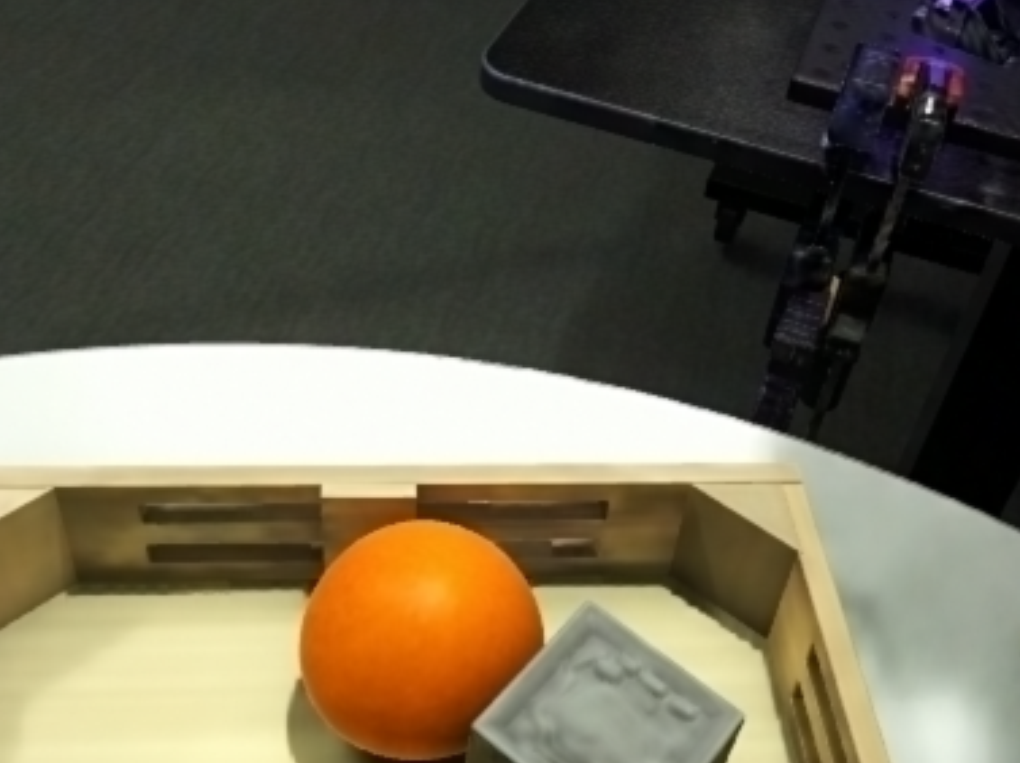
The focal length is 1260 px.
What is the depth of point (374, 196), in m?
1.840
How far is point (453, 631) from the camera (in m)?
0.346
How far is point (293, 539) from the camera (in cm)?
41.7
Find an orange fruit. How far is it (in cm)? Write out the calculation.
Location: (385, 637)
Endpoints: (342, 735), (486, 538)
Size in pixels = √((486 − 342)² + (735 − 538)²) = 244 px
Real size ≈ 6.8 cm
Depth = focal length × real size ÷ size in pixels = 1260 × 6.8 ÷ 244 = 35.1 cm
